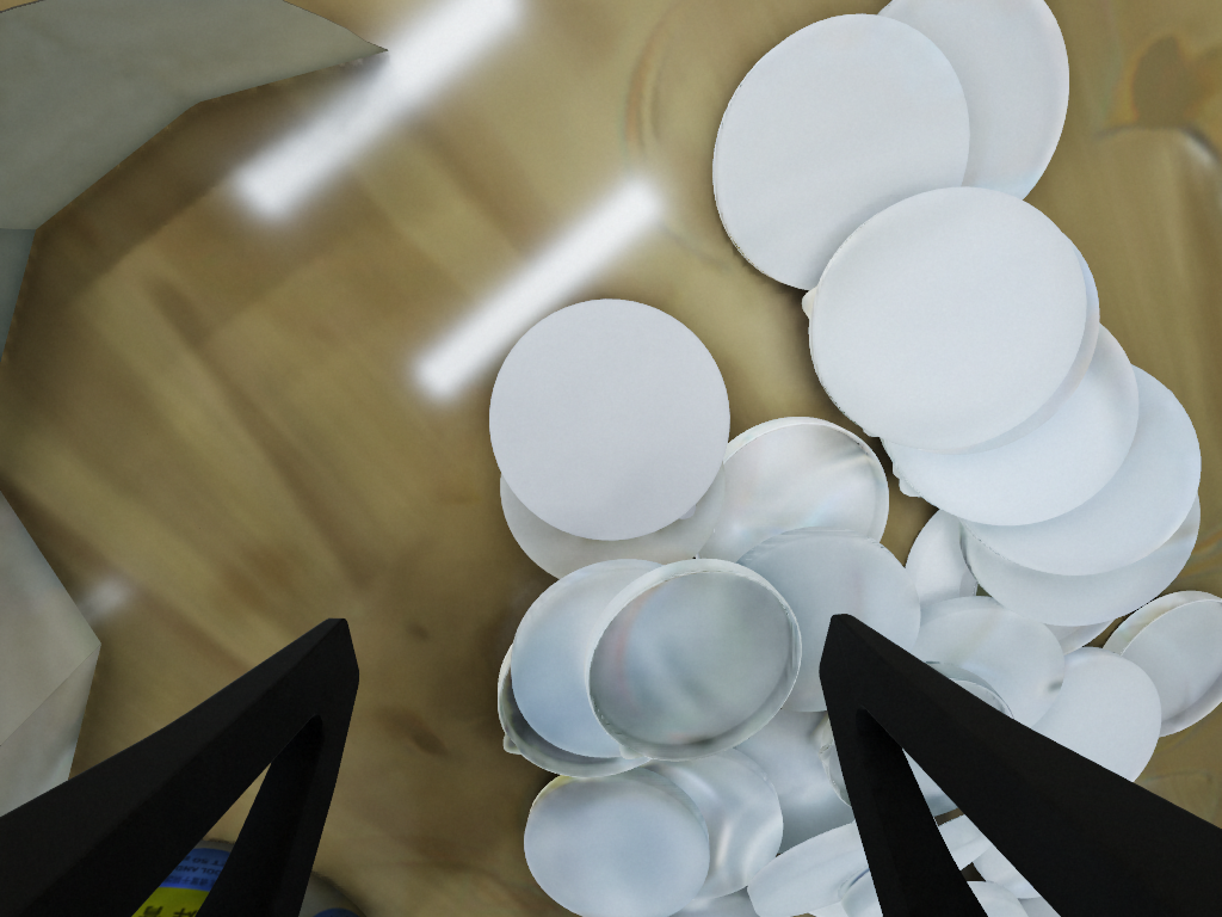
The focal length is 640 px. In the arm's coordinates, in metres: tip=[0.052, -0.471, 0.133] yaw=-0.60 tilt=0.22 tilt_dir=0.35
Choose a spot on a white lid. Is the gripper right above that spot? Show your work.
White lid: pixel (616, 407)
Going straight down, the gripper lands at: (563, 522)
Offset right in the picture ≈ 0.012 m
Offset up in the picture ≈ 0.030 m
Picture right, in the arm's axes = (cos(yaw), sin(yaw)) = (cos(-0.60), sin(-0.60)) = (0.825, -0.565)
Picture up, in the arm's axes = (-sin(yaw), cos(yaw)) = (0.565, 0.825)
Move = offset right * picture right + offset up * picture up = 0.012 * (0.825, -0.565) + 0.030 * (0.565, 0.825) = (0.027, 0.018) m
Target = tip + move = (0.052, -0.471) + (0.027, 0.018) = (0.079, -0.453) m
Length of the move = sqrt(0.027^2 + 0.018^2) = 0.032 m
Lined up (within 0.02 m)? 0.032 >= 0.02, so no
